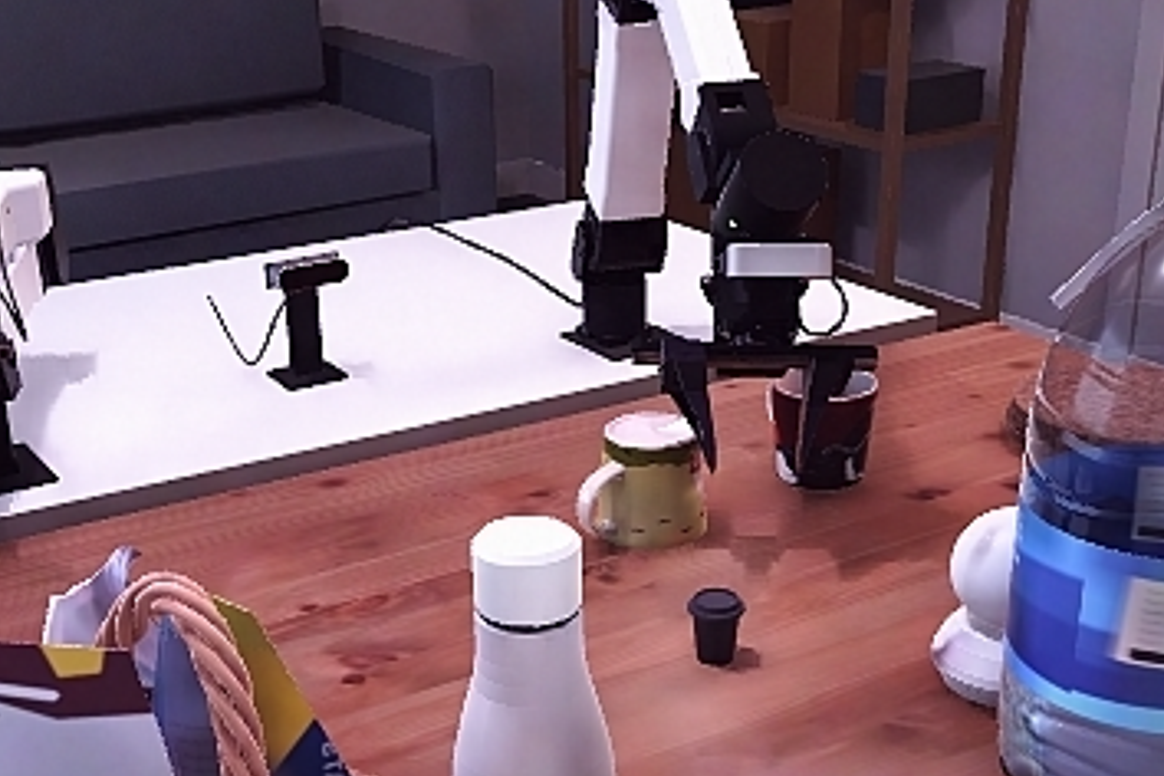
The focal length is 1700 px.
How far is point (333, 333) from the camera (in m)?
1.683
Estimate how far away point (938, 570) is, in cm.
119.7
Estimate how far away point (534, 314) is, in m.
1.720
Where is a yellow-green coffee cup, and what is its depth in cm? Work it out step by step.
Position in the image: (665, 481)
Edges: (642, 415), (642, 548)
Size in pixels = 548 - 415 = 133 px
Real size: about 10.1 cm
Distance = focal length * real size / size in pixels = 1700 * 10.1 / 133 = 129.1 cm
